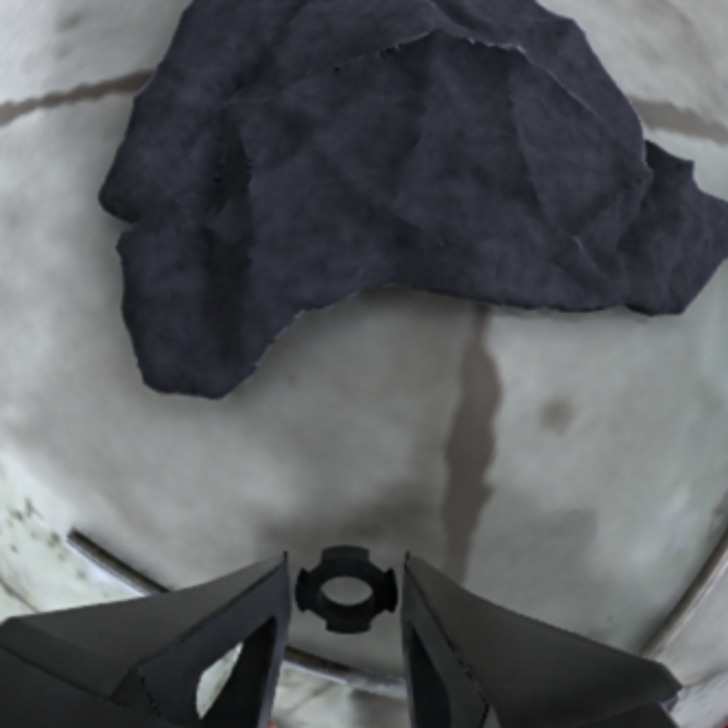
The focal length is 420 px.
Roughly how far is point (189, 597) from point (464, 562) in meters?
0.090

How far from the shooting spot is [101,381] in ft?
0.374

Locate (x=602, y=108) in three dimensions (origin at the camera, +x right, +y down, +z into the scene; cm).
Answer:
(7.3, -7.4, 9.5)

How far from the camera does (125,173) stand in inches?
3.67

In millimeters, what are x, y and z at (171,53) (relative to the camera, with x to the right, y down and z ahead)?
(-58, -88, 89)

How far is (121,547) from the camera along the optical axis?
12.1 cm

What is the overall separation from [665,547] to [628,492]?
3.8 centimetres

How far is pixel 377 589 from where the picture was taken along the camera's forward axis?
0.093 meters

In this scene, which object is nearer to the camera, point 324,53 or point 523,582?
point 324,53

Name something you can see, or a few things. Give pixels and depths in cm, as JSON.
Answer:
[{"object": "black lugged ring", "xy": [372, 576], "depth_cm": 9.3}, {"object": "dark grey cloth", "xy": [320, 143], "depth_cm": 8.8}]

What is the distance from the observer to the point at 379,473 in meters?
0.117

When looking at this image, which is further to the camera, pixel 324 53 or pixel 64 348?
pixel 64 348

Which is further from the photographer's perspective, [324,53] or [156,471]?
[156,471]

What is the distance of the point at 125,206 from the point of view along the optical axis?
3.70 inches

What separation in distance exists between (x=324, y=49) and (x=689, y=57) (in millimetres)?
147

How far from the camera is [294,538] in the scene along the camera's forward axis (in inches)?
4.70

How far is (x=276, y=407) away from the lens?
0.375ft

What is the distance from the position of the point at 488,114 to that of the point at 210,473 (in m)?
0.126
